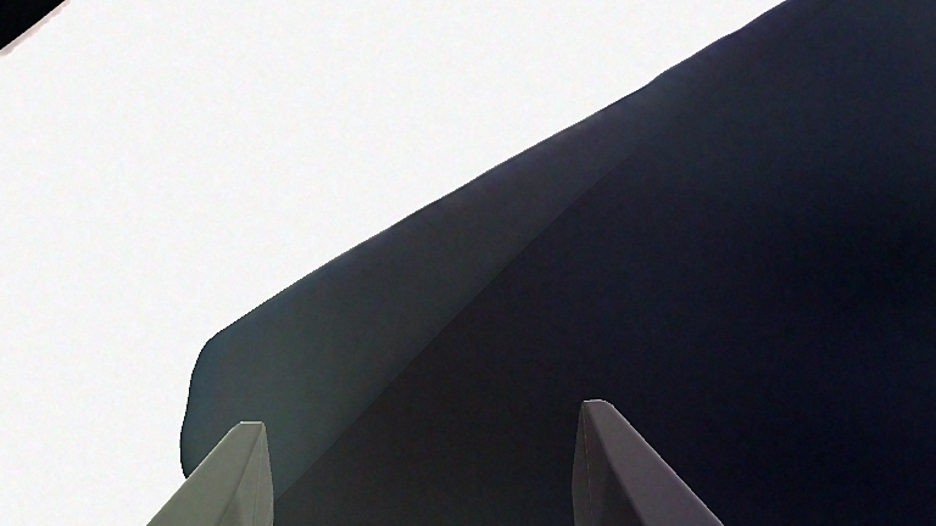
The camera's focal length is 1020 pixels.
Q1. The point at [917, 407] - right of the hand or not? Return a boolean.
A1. true

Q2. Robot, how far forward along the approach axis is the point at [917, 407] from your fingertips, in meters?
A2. roughly 0.069 meters

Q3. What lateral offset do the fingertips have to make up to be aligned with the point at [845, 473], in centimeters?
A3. right by 8.4 centimeters

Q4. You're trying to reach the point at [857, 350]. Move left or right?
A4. right

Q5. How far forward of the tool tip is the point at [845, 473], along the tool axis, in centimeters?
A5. roughly 5.8 centimeters

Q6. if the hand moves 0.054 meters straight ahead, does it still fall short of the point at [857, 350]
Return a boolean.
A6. true

